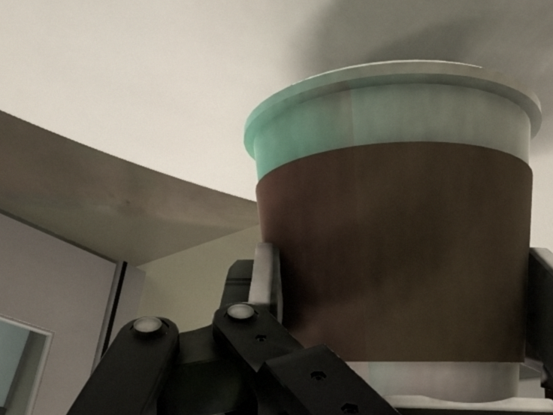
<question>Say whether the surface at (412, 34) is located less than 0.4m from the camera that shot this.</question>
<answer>yes</answer>
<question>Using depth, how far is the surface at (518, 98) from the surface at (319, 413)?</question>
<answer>0.103m</answer>
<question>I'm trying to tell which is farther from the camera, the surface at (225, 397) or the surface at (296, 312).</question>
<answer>the surface at (296, 312)</answer>
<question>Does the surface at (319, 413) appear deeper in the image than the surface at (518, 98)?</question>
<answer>no</answer>
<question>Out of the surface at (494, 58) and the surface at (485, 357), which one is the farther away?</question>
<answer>the surface at (494, 58)</answer>
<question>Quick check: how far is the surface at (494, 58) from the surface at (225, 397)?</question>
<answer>0.147m</answer>
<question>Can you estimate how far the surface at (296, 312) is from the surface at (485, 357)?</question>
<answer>0.046m</answer>
